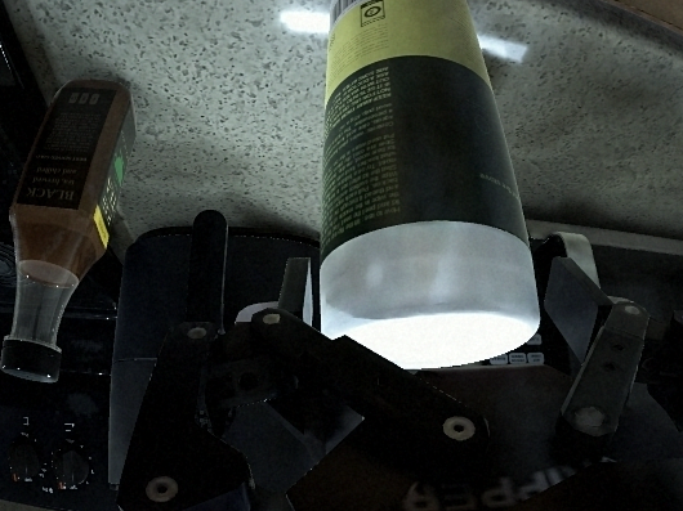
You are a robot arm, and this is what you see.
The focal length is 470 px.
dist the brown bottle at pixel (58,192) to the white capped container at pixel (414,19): 23.0cm
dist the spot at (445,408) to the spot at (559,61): 31.0cm
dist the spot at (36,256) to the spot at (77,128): 9.4cm
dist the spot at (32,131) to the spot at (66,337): 37.8cm
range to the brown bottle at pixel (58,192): 26.0cm
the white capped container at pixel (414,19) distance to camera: 19.6cm
